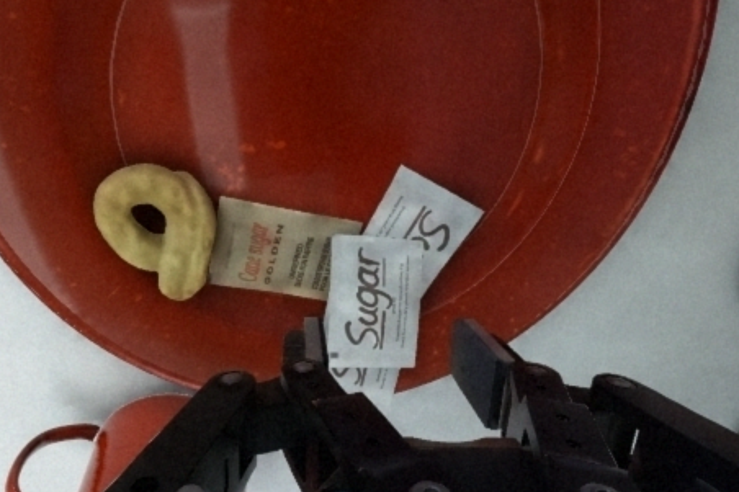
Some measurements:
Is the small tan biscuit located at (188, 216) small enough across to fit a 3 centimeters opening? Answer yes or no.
no
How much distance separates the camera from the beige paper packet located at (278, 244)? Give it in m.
0.19 meters
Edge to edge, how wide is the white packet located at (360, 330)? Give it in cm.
4 centimeters
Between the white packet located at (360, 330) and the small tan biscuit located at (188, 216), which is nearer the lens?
the small tan biscuit
